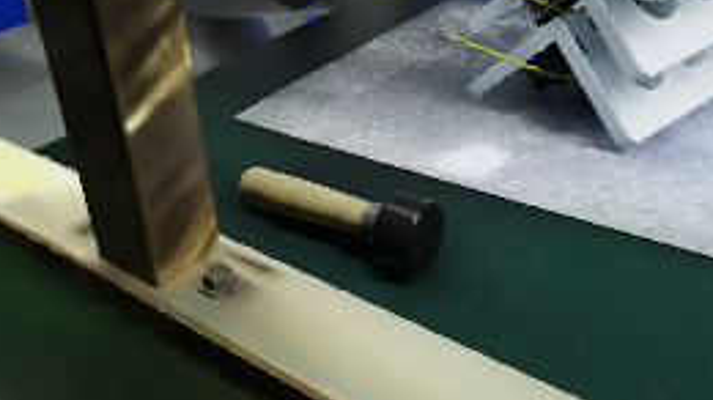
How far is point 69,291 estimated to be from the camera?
0.318 meters

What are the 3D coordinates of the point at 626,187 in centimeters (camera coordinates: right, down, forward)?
(13.8, -0.7, 37.6)

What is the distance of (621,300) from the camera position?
30.7 centimetres

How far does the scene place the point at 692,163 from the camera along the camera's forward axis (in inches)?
15.55

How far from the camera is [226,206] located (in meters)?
0.376

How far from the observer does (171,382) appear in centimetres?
27.2

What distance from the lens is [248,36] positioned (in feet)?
3.132

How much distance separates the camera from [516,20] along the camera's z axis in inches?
23.49

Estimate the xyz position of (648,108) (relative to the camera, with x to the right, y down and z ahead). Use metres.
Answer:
(0.164, -0.053, 0.413)

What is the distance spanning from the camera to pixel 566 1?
1.379 feet

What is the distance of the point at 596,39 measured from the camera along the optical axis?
0.412 metres
